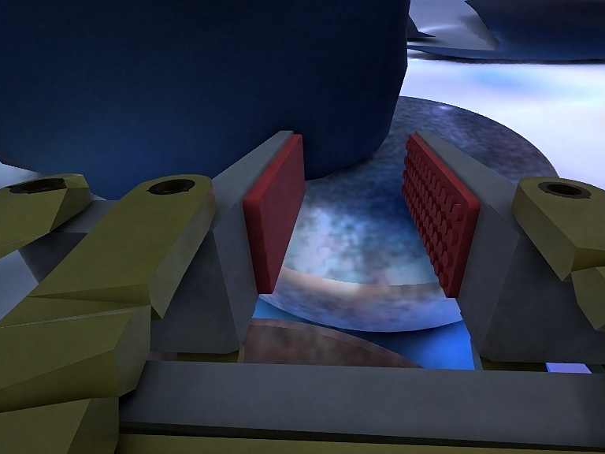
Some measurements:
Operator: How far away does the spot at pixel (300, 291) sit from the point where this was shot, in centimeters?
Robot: 8.6 cm
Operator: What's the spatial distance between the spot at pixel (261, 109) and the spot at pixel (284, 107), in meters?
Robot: 0.008 m
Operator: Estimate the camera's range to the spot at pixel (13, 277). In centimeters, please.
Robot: 12.9 cm
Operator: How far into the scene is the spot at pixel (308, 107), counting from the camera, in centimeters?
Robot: 10.3 cm
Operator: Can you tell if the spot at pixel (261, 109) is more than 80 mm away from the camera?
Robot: yes
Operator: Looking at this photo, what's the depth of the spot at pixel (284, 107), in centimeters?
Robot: 10.4 cm
